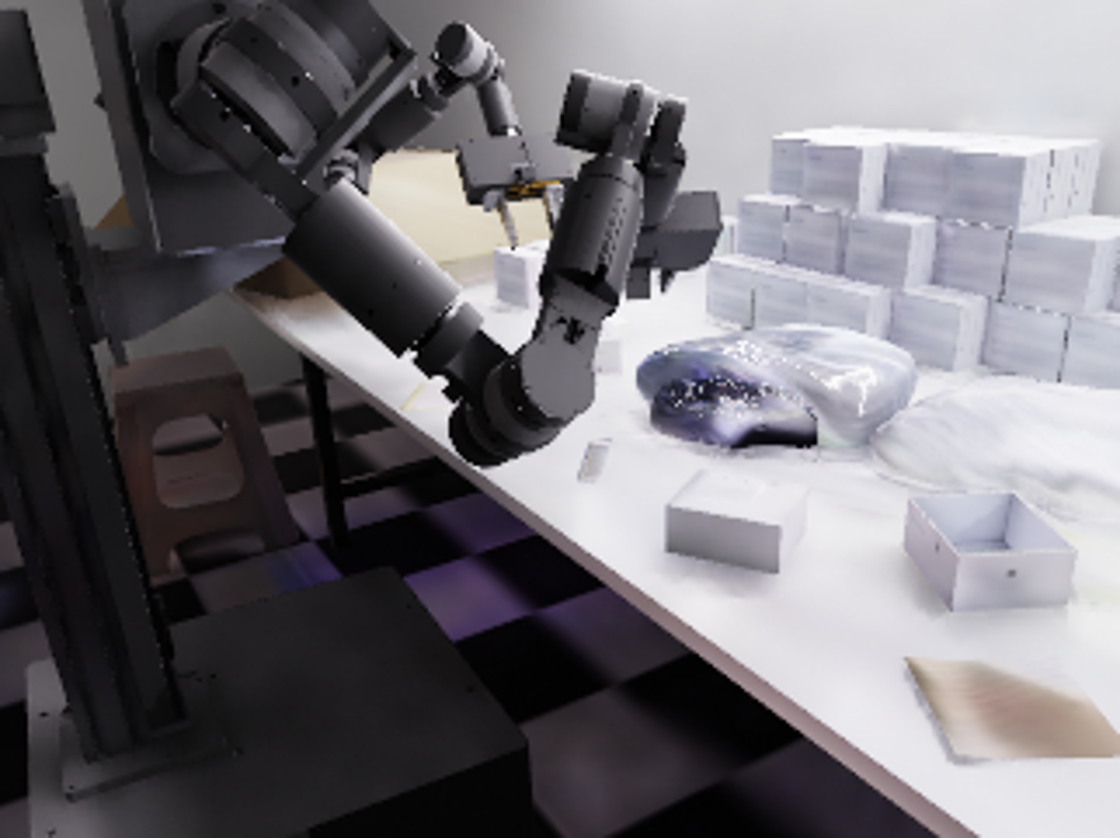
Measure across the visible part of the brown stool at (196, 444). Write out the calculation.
Physical size ≈ 45.5 cm
Opposite edges: (174, 355), (218, 531)
Size in the image = √((218 - 174)² + (531 - 355)²) = 181 px
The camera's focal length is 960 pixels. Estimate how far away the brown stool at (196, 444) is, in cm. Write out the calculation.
Depth = focal length × physical size / size in the image = 960 × 45.5 / 181 = 241.3 cm
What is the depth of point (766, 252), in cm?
137.8
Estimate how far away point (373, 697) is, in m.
1.316
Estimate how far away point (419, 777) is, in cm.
116.7
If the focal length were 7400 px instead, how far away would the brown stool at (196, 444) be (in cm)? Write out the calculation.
Depth = focal length × physical size / size in the image = 7400 × 45.5 / 181 = 1860.2 cm
